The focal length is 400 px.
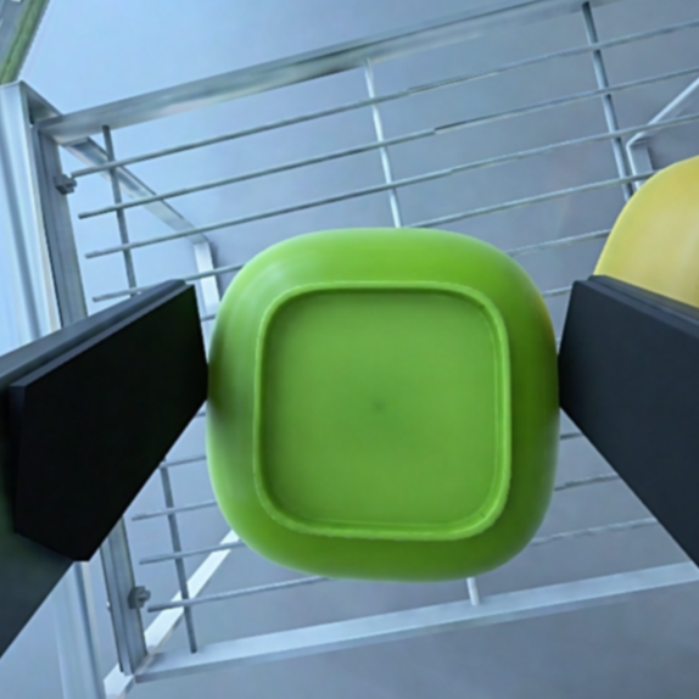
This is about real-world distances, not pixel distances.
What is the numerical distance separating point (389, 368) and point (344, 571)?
0.04 metres

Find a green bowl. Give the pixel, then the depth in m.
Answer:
[319,368], 0.081 m

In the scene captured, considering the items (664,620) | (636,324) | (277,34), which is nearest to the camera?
(636,324)

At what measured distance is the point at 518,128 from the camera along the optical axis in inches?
11.91

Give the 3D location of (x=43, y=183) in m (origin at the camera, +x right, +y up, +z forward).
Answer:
(-0.115, 0.062, 0.147)

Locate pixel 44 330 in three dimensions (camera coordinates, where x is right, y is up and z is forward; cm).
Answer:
(-9.9, 0.6, 12.7)

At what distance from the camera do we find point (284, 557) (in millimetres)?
83

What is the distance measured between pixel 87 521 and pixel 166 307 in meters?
0.04

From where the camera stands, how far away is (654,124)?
0.479 feet

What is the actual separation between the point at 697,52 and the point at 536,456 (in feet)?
1.26

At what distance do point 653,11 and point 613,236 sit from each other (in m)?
0.29

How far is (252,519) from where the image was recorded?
8.1 cm

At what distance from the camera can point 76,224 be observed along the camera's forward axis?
1.020 feet

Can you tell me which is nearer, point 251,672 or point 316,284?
point 316,284

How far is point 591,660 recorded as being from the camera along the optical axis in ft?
0.93

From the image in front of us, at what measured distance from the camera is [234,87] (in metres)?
0.15

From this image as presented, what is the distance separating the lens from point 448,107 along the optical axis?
305mm

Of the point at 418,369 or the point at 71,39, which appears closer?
the point at 418,369

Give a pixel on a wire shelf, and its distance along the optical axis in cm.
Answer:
(26, 193), 12.9 cm
